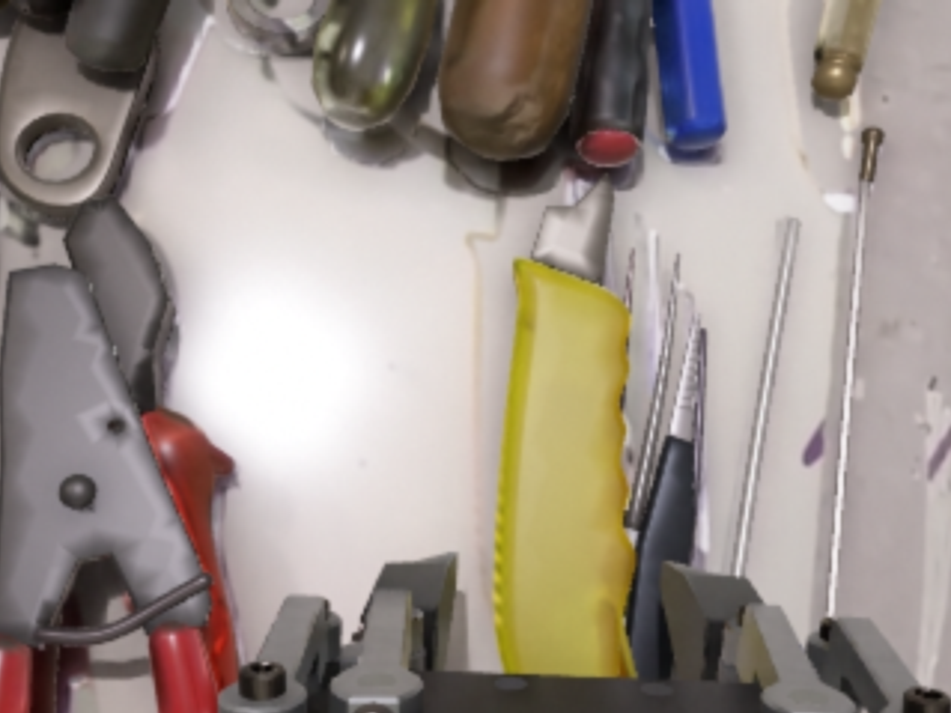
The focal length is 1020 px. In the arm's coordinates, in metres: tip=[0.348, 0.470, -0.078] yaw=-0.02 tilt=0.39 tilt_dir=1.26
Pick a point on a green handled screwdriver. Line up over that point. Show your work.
Green handled screwdriver: pixel (362, 37)
Where the gripper would land: (555, 570)
Gap right in the image ≈ -0.055 m
Gap up in the image ≈ 0.125 m
Image right, in the arm's axes = (cos(yaw), sin(yaw)) = (cos(-0.02), sin(-0.02)) = (1.000, -0.020)
Image up, in the arm's axes = (-sin(yaw), cos(yaw)) = (0.020, 1.000)
Move = gap right * image right + gap up * image up = -0.055 * (1.000, -0.020) + 0.125 * (0.020, 1.000) = (-0.052, 0.126) m
New position = tip + move = (0.348, 0.470) + (-0.052, 0.126) = (0.296, 0.596) m
Distance to move = sqrt((-0.052)^2 + 0.126^2) = 0.136 m
Lined up before moving (within 0.02 m)? 0.136 >= 0.02, so no
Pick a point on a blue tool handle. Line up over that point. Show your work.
Blue tool handle: pixel (702, 82)
Where the gripper would land: (555, 570)
Gap right in the image ≈ 0.034 m
Gap up in the image ≈ 0.131 m
Image right, in the arm's axes = (cos(yaw), sin(yaw)) = (cos(-0.02), sin(-0.02)) = (1.000, -0.020)
Image up, in the arm's axes = (-sin(yaw), cos(yaw)) = (0.020, 1.000)
Move = gap right * image right + gap up * image up = 0.034 * (1.000, -0.020) + 0.131 * (0.020, 1.000) = (0.037, 0.130) m
New position = tip + move = (0.348, 0.470) + (0.037, 0.130) = (0.385, 0.600) m
Distance to move = sqrt(0.037^2 + 0.130^2) = 0.135 m
Lined up before moving (within 0.02 m)? 0.135 >= 0.02, so no
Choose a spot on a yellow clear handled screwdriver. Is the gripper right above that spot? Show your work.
Yellow clear handled screwdriver: pixel (848, 58)
Where the gripper would land: (555, 570)
Gap right in the image ≈ 0.077 m
Gap up in the image ≈ 0.146 m
Image right, in the arm's axes = (cos(yaw), sin(yaw)) = (cos(-0.02), sin(-0.02)) = (1.000, -0.020)
Image up, in the arm's axes = (-sin(yaw), cos(yaw)) = (0.020, 1.000)
Move = gap right * image right + gap up * image up = 0.077 * (1.000, -0.020) + 0.146 * (0.020, 1.000) = (0.080, 0.144) m
New position = tip + move = (0.348, 0.470) + (0.080, 0.144) = (0.428, 0.614) m
Distance to move = sqrt(0.080^2 + 0.144^2) = 0.165 m
Lined up (within 0.02 m)? 0.165 >= 0.02, so no
